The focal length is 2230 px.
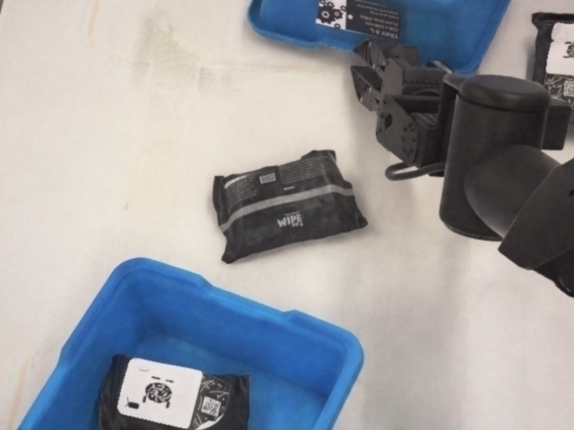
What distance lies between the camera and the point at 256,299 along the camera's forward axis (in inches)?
79.10

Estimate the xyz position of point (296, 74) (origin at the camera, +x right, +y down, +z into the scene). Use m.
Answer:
(0.009, -0.136, 2.161)

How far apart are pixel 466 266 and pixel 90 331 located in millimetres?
352

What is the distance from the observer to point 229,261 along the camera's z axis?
203.2cm

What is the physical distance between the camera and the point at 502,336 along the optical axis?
6.463 feet

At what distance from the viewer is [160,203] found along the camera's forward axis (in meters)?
2.079

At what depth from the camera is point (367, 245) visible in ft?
6.683

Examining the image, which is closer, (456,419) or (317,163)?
(456,419)

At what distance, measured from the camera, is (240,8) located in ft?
7.270

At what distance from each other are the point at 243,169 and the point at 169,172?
0.069 meters

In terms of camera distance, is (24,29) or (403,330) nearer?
(403,330)

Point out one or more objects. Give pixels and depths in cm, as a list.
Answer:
- black packet (305, 186): 203.6 cm

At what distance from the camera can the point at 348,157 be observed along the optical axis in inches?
82.60

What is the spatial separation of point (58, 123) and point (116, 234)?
0.148 metres

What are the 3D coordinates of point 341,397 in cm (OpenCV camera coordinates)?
(4.5, 15.1, 185.0)

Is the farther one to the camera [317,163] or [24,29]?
[24,29]

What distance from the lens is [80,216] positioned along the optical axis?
2076 millimetres

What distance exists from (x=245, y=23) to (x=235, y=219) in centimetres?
25.8
